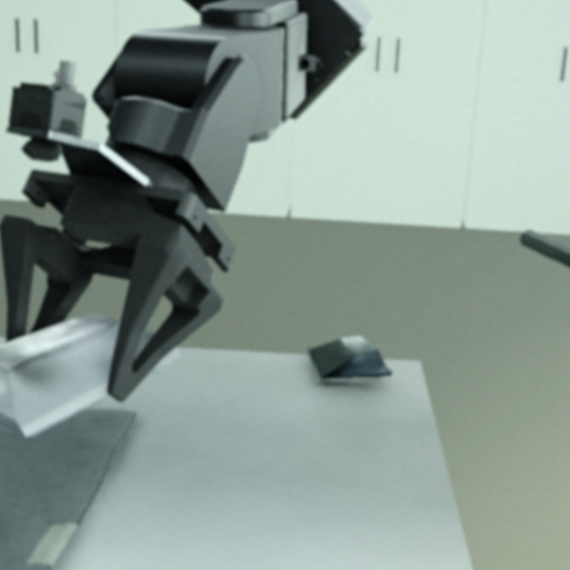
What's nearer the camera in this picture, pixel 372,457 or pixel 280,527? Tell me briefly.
Pixel 280,527 sits closer.
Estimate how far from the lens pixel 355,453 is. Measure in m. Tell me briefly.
The depth is 0.622 m.
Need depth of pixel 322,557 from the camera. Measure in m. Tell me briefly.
That's 0.503 m.
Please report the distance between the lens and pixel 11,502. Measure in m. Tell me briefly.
Its depth is about 0.528 m.
